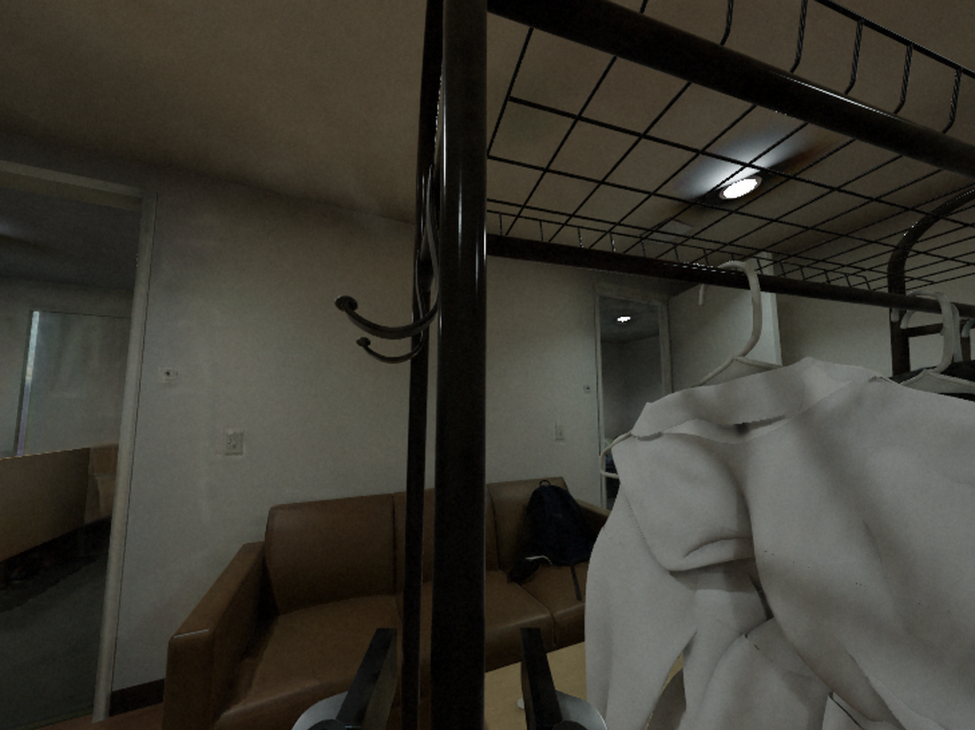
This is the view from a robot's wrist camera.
The end effector reaches point [824, 675] with its fingertips after moving 24.1 cm right, 8.9 cm down and 9.7 cm forward.
The gripper is lined up with point [974, 469] once it moves 28.2 cm right and 5.7 cm up.
Along where the gripper points, the separation between its tips and point [974, 469] is 5.0 cm.
